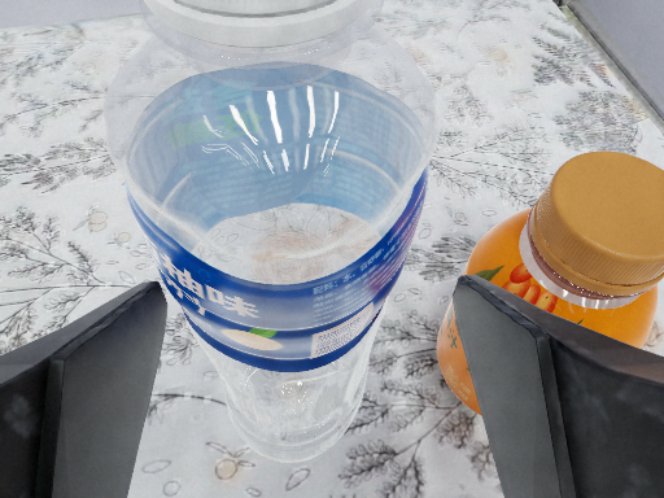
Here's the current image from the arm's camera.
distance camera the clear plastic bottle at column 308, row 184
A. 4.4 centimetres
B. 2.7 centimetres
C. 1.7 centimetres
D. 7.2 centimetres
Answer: D
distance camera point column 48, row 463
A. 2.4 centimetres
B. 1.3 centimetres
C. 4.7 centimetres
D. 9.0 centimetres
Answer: D
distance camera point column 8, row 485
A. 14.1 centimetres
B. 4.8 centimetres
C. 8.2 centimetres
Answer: C
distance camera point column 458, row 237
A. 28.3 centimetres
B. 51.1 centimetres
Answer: A
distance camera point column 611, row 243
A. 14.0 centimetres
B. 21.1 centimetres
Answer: A
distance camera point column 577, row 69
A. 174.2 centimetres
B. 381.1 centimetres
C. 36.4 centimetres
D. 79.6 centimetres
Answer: C
